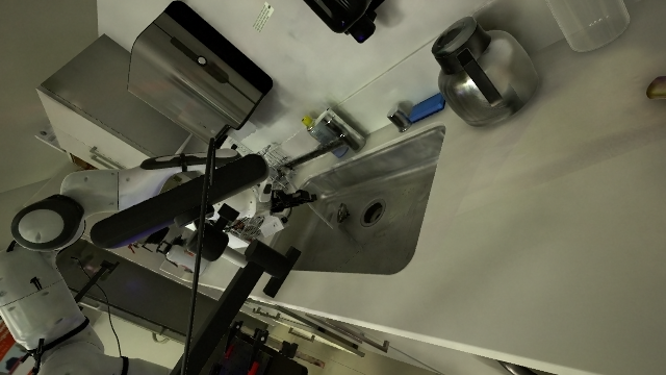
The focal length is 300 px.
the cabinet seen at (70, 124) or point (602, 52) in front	point (602, 52)
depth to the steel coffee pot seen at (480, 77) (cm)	52.7
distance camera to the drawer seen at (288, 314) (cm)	128.2
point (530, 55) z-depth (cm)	66.2
